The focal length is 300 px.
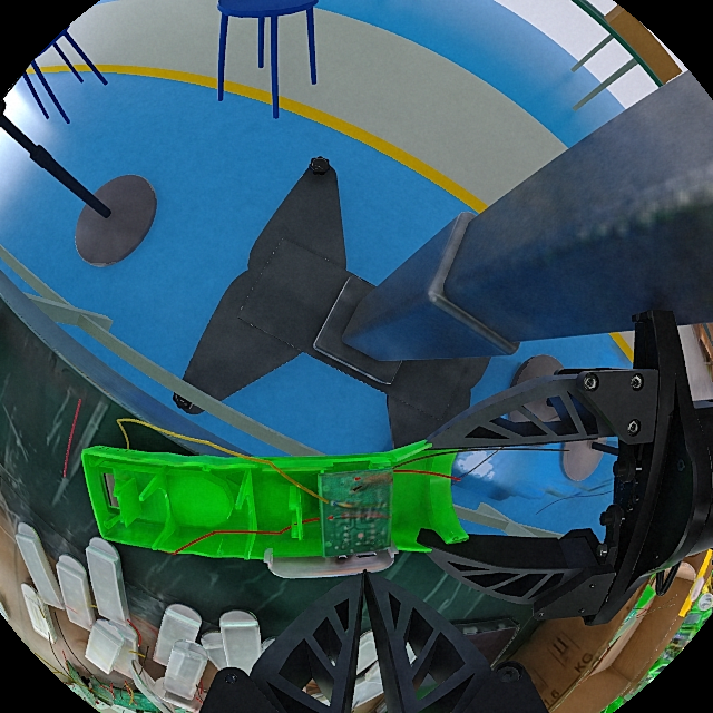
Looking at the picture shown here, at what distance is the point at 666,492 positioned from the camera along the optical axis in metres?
0.061

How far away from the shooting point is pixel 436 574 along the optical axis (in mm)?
130

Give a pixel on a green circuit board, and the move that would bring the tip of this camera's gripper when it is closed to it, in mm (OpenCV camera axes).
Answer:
(364, 498), offset (0, -27, 8)

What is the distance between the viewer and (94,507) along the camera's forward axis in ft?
0.265

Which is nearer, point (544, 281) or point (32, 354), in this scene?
point (32, 354)

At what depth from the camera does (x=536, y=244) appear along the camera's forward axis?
14.2cm

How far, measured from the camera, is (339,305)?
0.739 metres

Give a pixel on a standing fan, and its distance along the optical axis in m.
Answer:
(115, 213), 0.676 m

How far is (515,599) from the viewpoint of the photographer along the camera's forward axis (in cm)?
8.7

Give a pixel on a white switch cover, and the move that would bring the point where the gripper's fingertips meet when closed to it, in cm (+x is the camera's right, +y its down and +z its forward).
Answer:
(276,564), offset (-3.3, 0.1, 0.1)

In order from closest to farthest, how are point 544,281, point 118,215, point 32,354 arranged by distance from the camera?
point 32,354 < point 544,281 < point 118,215

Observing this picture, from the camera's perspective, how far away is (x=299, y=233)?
80.3cm

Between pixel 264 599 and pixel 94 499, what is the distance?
9.3cm

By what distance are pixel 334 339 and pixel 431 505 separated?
62.3 cm

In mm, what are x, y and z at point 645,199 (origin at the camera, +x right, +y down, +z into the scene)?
(117, -63, 70)

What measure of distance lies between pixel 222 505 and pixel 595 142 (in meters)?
0.265

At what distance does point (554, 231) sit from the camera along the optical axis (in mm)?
127

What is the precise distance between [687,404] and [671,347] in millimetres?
23

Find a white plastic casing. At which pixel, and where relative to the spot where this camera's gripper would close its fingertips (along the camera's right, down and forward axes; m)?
(185,625), offset (-0.091, 0.061, 0.001)

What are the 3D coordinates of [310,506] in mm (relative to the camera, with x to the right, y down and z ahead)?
(-19, 62, 113)

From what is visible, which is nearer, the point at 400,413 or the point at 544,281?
the point at 544,281
